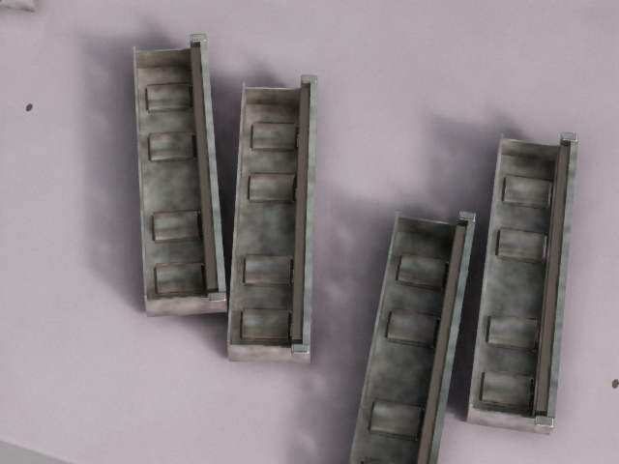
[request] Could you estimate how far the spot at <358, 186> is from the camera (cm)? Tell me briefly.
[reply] It's roughly 59.9 cm from the lens.
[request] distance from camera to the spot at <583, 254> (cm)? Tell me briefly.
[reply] Roughly 58.3 cm from the viewpoint.
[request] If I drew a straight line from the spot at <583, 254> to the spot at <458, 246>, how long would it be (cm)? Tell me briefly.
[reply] approx 5.0 cm
